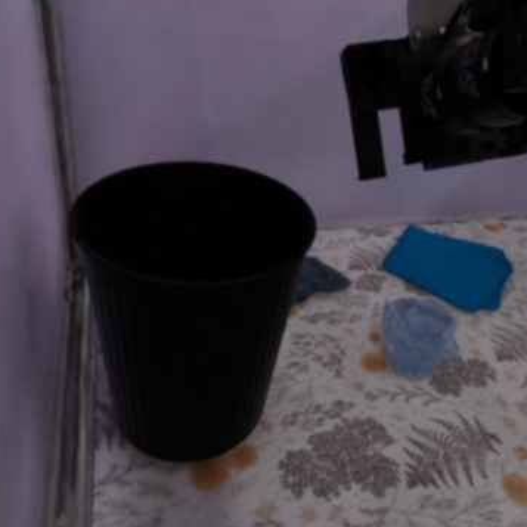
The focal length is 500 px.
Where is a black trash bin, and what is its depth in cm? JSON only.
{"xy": [211, 242], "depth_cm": 63.9}
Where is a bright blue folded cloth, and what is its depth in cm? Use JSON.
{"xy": [480, 284], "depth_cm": 93.0}
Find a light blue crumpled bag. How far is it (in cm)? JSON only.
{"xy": [434, 331], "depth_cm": 70.9}
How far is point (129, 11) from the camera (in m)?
0.740
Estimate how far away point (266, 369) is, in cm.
54.0
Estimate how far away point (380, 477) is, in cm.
57.7
